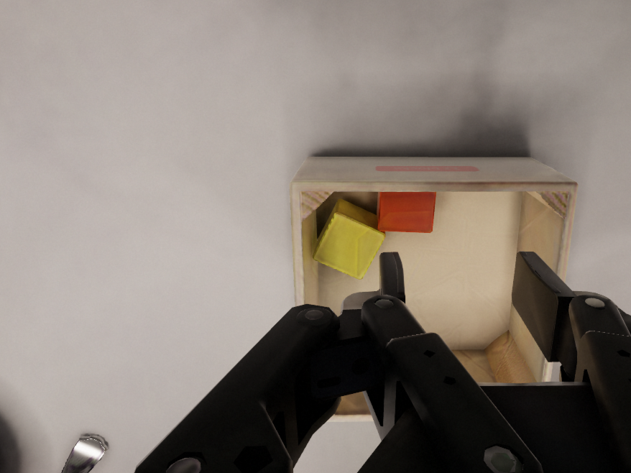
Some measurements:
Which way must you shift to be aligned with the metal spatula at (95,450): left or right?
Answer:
left
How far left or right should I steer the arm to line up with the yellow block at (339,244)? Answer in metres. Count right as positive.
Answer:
-0.048
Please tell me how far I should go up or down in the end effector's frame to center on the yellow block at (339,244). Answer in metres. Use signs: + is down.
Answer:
0.016
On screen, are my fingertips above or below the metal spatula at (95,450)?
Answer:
Above.
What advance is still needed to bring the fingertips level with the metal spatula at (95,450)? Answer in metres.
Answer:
0.100
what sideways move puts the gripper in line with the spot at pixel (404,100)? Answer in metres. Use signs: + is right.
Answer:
-0.012
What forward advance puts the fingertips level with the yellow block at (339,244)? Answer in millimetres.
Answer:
71
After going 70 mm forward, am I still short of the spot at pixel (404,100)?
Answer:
Yes.
